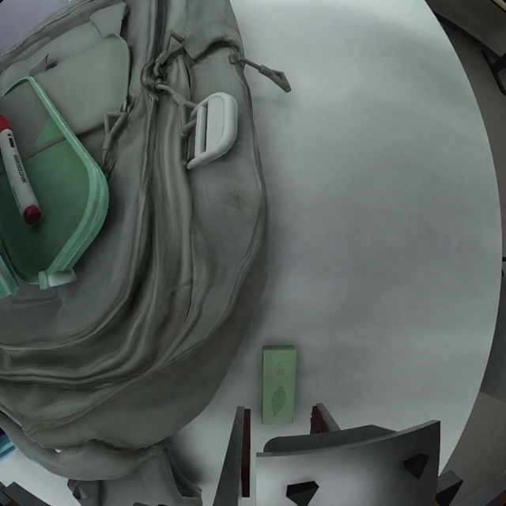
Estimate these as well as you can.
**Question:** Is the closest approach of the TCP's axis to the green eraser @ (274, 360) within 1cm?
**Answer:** no

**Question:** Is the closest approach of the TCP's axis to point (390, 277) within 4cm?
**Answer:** no

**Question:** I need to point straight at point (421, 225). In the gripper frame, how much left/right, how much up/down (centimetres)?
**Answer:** right by 11.4cm, up by 11.2cm

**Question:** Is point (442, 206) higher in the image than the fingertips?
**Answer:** yes

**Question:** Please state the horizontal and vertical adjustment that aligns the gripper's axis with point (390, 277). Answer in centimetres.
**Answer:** right by 8.2cm, up by 7.4cm

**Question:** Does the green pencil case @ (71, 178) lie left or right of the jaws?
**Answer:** left

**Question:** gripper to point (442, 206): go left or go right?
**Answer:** right

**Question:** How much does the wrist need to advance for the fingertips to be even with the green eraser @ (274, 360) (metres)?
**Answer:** roughly 0.031m

